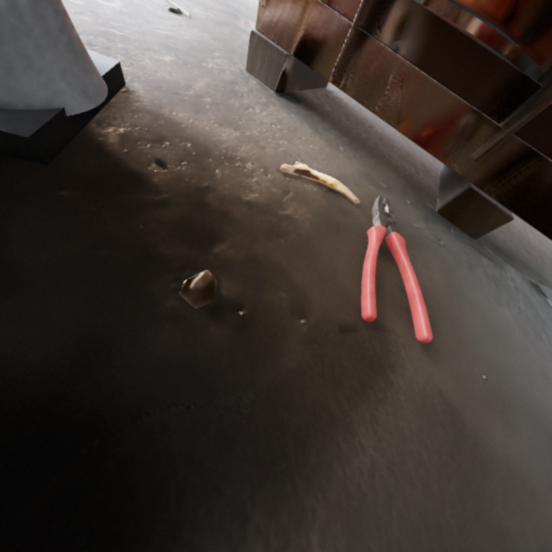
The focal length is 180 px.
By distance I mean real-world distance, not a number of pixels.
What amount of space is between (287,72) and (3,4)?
1.294 feet

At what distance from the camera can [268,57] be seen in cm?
34.7

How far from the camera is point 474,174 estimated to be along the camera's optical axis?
0.309 meters

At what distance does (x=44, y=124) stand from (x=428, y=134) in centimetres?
48.1

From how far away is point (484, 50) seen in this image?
0.245 metres

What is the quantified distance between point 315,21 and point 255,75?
13.2 centimetres

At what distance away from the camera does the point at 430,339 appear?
0.561 feet

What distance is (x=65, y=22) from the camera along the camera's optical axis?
0.461 ft

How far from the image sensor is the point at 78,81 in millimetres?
153

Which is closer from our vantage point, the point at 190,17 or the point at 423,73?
the point at 423,73

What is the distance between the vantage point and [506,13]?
8.28 inches

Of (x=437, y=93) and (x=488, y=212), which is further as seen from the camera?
(x=488, y=212)

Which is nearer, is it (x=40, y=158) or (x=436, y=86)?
(x=40, y=158)

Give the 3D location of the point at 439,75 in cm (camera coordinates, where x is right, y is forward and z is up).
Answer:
(24.6, 27.5, 30.2)

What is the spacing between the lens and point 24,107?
0.445 ft

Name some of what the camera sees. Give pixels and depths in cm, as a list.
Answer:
- red handled pliers [384, 218]: 24.8 cm
- long thin curved scrap [306, 173]: 25.1 cm
- grey block [285, 67]: 34.9 cm
- small pebble [203, 288]: 13.4 cm

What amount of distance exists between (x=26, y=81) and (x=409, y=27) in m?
0.450

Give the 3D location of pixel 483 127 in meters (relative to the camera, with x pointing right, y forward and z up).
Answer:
(0.312, 0.275, 0.224)
